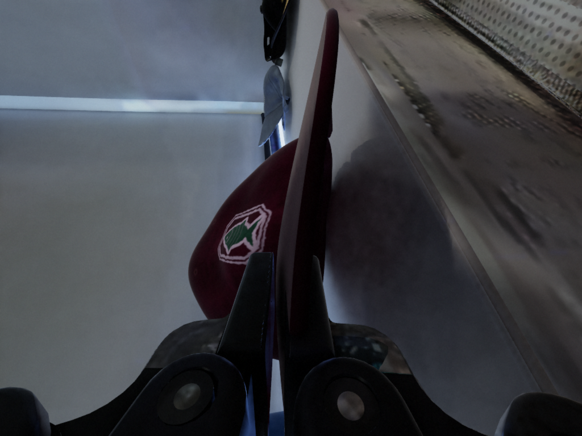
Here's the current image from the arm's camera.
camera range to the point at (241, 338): 3.4 centimeters
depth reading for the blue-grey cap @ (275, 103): 57.5 centimeters
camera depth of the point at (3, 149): 66.6 centimeters
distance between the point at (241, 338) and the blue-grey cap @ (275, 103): 62.8 centimeters
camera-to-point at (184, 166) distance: 67.8 centimeters
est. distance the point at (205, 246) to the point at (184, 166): 59.8 centimeters
